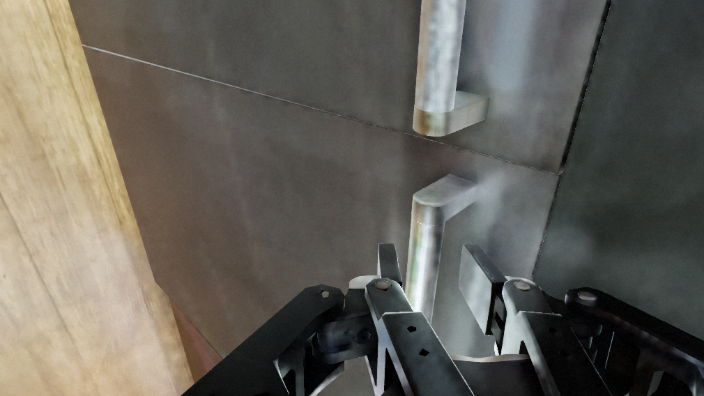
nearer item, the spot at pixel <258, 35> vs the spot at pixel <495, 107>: the spot at pixel <495, 107>
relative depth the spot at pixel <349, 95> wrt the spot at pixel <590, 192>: 7.1 centimeters
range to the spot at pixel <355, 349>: 11.8 centimeters
